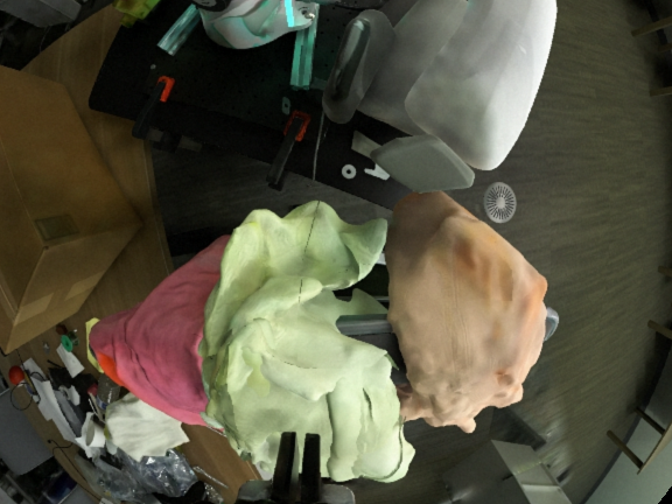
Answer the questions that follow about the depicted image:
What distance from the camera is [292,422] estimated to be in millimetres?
126

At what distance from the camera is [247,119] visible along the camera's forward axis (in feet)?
1.18

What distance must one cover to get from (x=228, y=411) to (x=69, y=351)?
795mm

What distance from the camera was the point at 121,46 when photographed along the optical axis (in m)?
0.32

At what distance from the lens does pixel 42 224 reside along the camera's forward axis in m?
0.25

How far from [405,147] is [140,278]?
586 millimetres

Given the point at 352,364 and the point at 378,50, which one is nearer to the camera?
the point at 352,364

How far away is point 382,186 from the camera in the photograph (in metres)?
0.40

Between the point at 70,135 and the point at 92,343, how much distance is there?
0.49 metres

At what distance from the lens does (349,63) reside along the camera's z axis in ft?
0.59

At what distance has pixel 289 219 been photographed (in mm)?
215

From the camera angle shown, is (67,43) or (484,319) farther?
(67,43)

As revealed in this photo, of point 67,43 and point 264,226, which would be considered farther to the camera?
point 67,43

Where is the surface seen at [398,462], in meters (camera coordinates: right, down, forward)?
(0.041, 0.134, 0.149)

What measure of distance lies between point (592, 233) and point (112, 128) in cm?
220.2

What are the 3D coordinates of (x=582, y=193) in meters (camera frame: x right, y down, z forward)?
(1.426, -0.321, 1.233)

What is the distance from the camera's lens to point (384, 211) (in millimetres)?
1210

